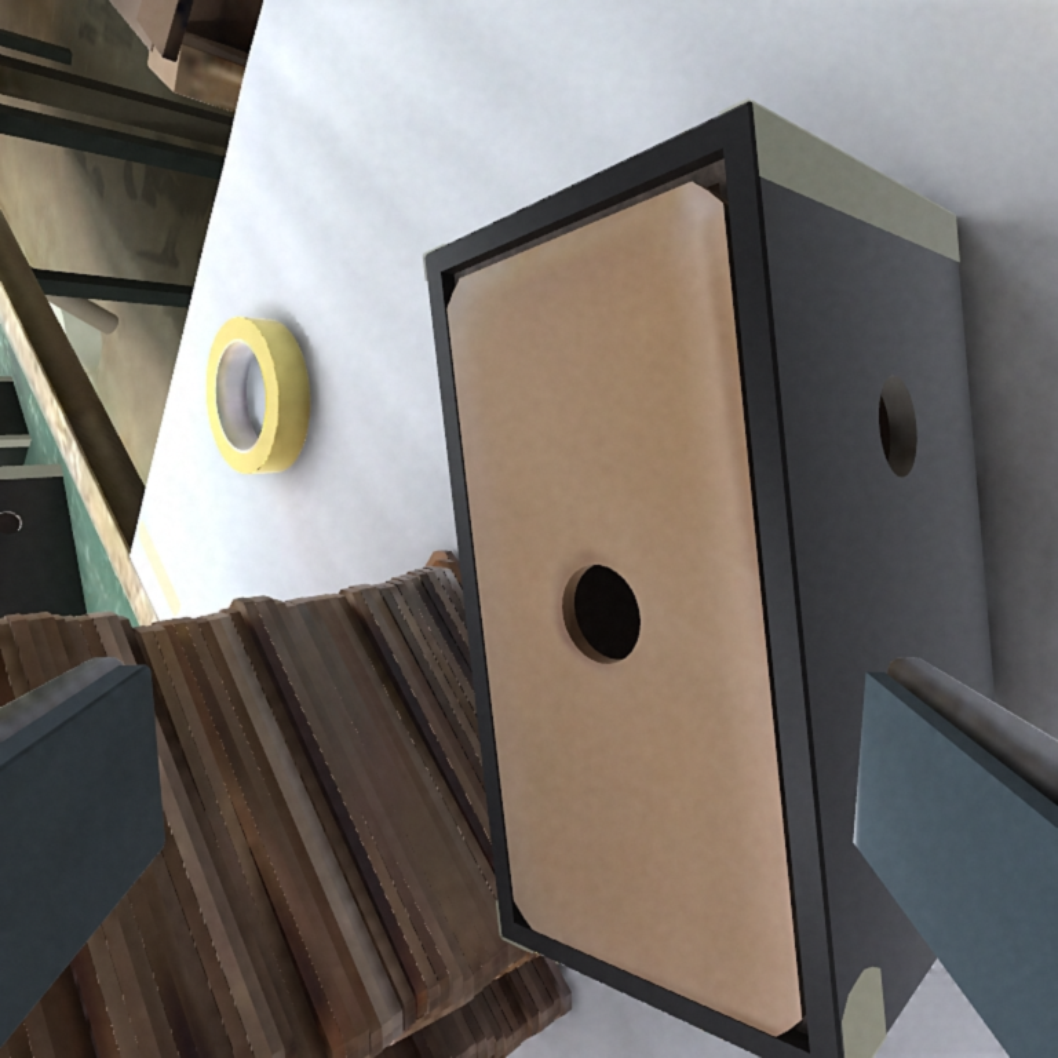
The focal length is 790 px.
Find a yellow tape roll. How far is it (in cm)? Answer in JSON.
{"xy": [280, 361], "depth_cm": 52.3}
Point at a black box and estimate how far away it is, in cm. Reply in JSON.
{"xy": [864, 254], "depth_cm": 19.8}
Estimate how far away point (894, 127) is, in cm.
26.3
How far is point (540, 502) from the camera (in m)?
0.213
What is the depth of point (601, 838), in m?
0.211
